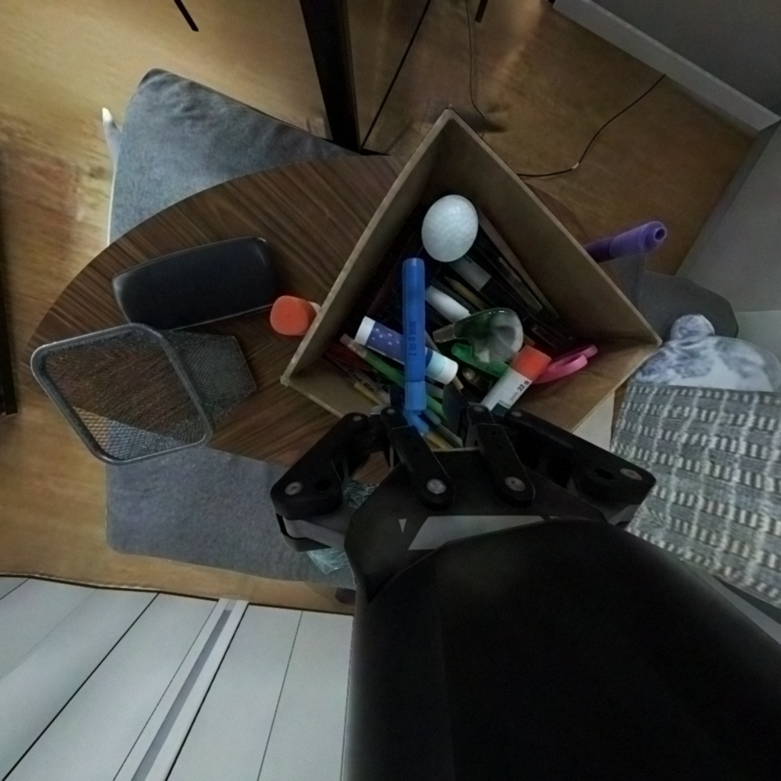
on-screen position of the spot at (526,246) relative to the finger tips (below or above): Above
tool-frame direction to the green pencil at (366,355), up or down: Up
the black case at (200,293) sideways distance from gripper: Left by 19.8 cm
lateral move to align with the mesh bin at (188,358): Left by 25.2 cm
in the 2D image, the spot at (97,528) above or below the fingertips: Below
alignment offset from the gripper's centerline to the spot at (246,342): Left by 18.4 cm, then up by 1.7 cm
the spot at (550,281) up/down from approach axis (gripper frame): Up by 8.0 cm
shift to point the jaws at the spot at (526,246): Right by 9.1 cm, then up by 10.5 cm
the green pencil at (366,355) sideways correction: Left by 4.2 cm
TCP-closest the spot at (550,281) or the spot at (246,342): The spot at (550,281)
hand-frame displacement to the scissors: Right by 14.2 cm, then up by 0.5 cm, then forward by 5.2 cm
